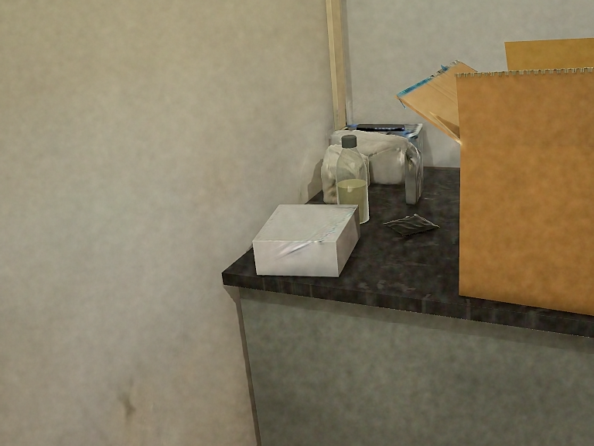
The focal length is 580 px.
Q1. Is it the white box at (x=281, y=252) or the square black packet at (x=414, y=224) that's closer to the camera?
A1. white box

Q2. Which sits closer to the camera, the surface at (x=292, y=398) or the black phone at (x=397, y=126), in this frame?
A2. surface at (x=292, y=398)

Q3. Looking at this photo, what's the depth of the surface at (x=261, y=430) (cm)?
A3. 114.4

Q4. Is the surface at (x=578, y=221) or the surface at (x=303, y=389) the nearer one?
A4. surface at (x=578, y=221)

